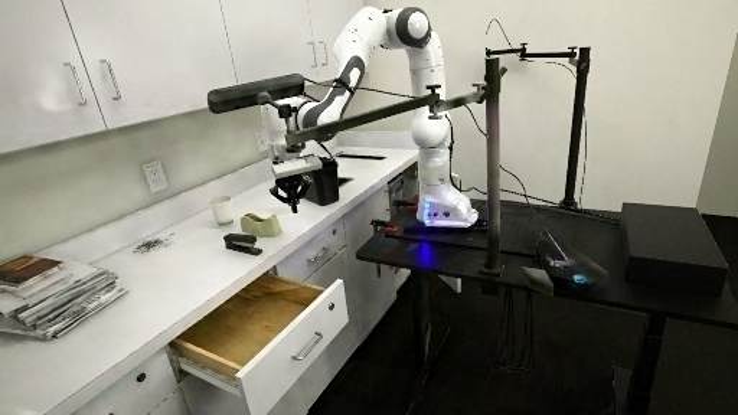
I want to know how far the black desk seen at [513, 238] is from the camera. Around 1.32 meters
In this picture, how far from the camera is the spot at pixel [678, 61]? Around 1.62 meters
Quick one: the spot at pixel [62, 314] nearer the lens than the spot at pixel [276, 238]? Yes
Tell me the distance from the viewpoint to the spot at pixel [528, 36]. Around 1.85 meters
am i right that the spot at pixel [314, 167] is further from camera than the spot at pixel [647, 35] No
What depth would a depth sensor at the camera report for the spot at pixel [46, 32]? Around 0.96 meters
